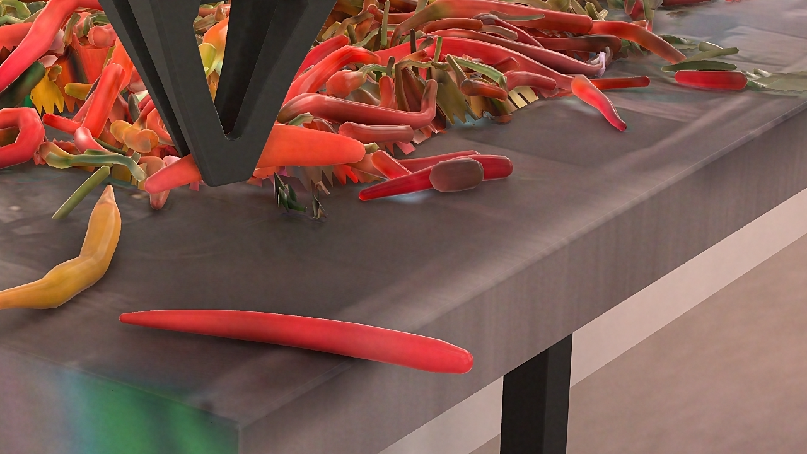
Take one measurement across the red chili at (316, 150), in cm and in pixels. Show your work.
Physical size: about 1.1 cm
Endpoints: (315, 129), (317, 165)
Size in the image = sqrt((317 - 315)^2 + (165 - 129)^2) = 36 px
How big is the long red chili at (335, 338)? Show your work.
Physical size: about 9.4 cm
Endpoints: (157, 310), (473, 360)
Size in the image = sqrt((473 - 157)^2 + (360 - 310)^2) = 320 px
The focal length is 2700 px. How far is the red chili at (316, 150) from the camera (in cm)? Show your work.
Distance = focal length * physical size / size in the image = 2700 * 1.1 / 36 = 82.5 cm
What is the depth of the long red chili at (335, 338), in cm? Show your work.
Distance = focal length * physical size / size in the image = 2700 * 9.4 / 320 = 79.3 cm
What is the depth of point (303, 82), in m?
0.92
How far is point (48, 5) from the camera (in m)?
0.95
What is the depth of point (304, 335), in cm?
75.9
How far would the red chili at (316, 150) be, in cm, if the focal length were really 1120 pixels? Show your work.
Distance = focal length * physical size / size in the image = 1120 * 1.1 / 36 = 34.2 cm
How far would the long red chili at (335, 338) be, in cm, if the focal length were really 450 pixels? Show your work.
Distance = focal length * physical size / size in the image = 450 * 9.4 / 320 = 13.2 cm
